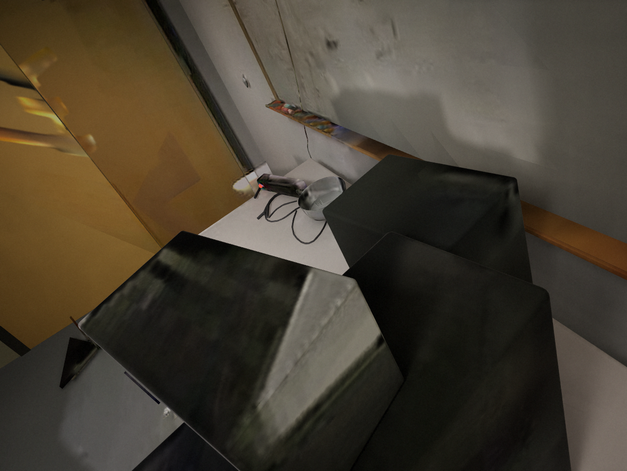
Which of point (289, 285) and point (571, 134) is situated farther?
point (571, 134)

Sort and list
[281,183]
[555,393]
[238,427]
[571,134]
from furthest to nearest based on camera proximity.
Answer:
1. [281,183]
2. [571,134]
3. [555,393]
4. [238,427]

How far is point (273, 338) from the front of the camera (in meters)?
0.273

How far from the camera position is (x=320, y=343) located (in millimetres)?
268

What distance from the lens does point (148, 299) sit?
1.201 ft

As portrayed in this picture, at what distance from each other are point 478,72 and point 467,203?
0.821 ft

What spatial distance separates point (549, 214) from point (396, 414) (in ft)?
1.692

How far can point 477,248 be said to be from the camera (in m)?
0.535

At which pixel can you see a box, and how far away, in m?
(303, 350), 0.258 m

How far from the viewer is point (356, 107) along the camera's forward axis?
1.135m

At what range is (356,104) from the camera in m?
1.120

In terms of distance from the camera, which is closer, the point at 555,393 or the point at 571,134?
the point at 555,393

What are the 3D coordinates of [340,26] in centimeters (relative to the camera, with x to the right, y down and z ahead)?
(5.9, -46.4, 96.1)

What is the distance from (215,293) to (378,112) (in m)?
0.817

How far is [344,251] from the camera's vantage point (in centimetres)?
70.3

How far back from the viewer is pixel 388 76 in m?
0.902

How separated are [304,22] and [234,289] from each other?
0.981 m

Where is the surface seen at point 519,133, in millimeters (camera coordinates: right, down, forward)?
(316, -156, 661)
